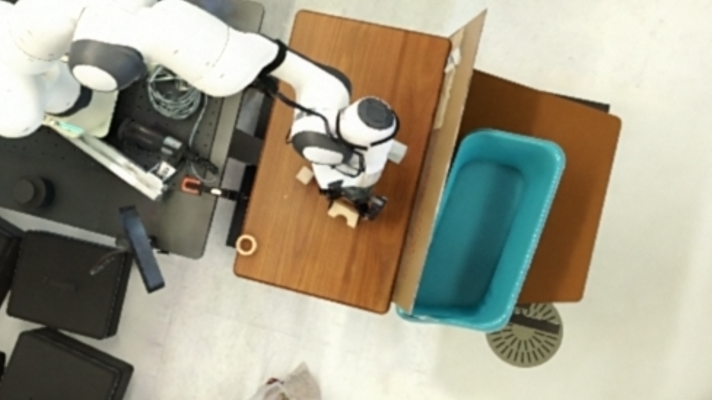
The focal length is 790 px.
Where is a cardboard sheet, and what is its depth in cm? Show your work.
Position in the image: (447, 133)
Endpoints: (399, 306), (468, 22)
Size in the image = sqrt((468 - 399)**2 + (306 - 22)**2) = 292 px
Real size ~ 60.1 cm
Depth = focal length * real size / size in the image = 790 * 60.1 / 292 = 162.6 cm
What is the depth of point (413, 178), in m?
1.662
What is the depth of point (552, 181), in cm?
158.5
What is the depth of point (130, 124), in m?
1.788
